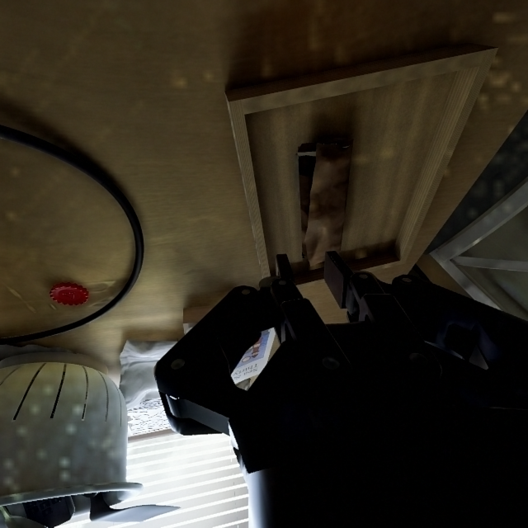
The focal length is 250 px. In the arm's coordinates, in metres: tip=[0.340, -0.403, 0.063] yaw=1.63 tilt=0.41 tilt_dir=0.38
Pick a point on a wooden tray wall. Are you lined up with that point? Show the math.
Wooden tray wall: pixel (419, 71)
Spot straight below the gripper: (277, 201)
Offset right in the image ≈ 0.085 m
Offset up in the image ≈ 0.091 m
Image right, in the arm's axes = (cos(yaw), sin(yaw)) = (cos(1.63), sin(1.63)) = (-0.059, 0.998)
Image up, in the arm's axes = (-sin(yaw), cos(yaw)) = (-0.998, -0.059)
Move = offset right × image right + offset up × image up = 0.085 × (-0.059, 0.998) + 0.091 × (-0.998, -0.059) = (-0.096, 0.079) m
Goal = tip + move = (0.340, -0.403) + (-0.096, 0.079) = (0.244, -0.324) m
Distance to move = √((-0.096)² + 0.079²) = 0.124 m
Lined up (within 0.02 m)? 0.124 ≥ 0.02, so no
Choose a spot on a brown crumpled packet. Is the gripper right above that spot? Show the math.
Brown crumpled packet: pixel (321, 190)
Spot straight below the gripper: (277, 201)
Offset right in the image ≈ 0.032 m
Offset up in the image ≈ 0.016 m
Image right, in the arm's axes = (cos(yaw), sin(yaw)) = (cos(1.63), sin(1.63)) = (-0.059, 0.998)
Image up, in the arm's axes = (-sin(yaw), cos(yaw)) = (-0.998, -0.059)
Move = offset right × image right + offset up × image up = 0.032 × (-0.059, 0.998) + 0.016 × (-0.998, -0.059) = (-0.018, 0.031) m
Goal = tip + move = (0.340, -0.403) + (-0.018, 0.031) = (0.322, -0.372) m
Distance to move = √((-0.018)² + 0.031²) = 0.036 m
Lined up (within 0.02 m)? 0.036 ≥ 0.02, so no
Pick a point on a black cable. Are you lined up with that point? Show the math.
Black cable: pixel (91, 170)
Spot straight below the gripper: (277, 201)
Offset right in the image ≈ -0.134 m
Offset up in the image ≈ 0.045 m
Image right, in the arm's axes = (cos(yaw), sin(yaw)) = (cos(1.63), sin(1.63)) = (-0.059, 0.998)
Image up, in the arm's axes = (-sin(yaw), cos(yaw)) = (-0.998, -0.059)
Move = offset right × image right + offset up × image up = -0.134 × (-0.059, 0.998) + 0.045 × (-0.998, -0.059) = (-0.037, -0.136) m
Goal = tip + move = (0.340, -0.403) + (-0.037, -0.136) = (0.303, -0.539) m
Distance to move = √((-0.037)² + (-0.136)²) = 0.141 m
Lined up (within 0.02 m)? 0.141 ≥ 0.02, so no
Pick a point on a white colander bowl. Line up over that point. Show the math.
White colander bowl: pixel (94, 450)
Spot straight below the gripper: (277, 201)
Offset right in the image ≈ -0.224 m
Offset up in the image ≈ -0.201 m
Image right, in the arm's axes = (cos(yaw), sin(yaw)) = (cos(1.63), sin(1.63)) = (-0.059, 0.998)
Image up, in the arm's axes = (-sin(yaw), cos(yaw)) = (-0.998, -0.059)
Move = offset right × image right + offset up × image up = -0.224 × (-0.059, 0.998) + (-0.201) × (-0.998, -0.059) = (0.214, -0.212) m
Goal = tip + move = (0.340, -0.403) + (0.214, -0.212) = (0.554, -0.615) m
Distance to move = √(0.214² + (-0.212)²) = 0.301 m
Already lined up (within 0.02 m)? 0.301 ≥ 0.02, so no
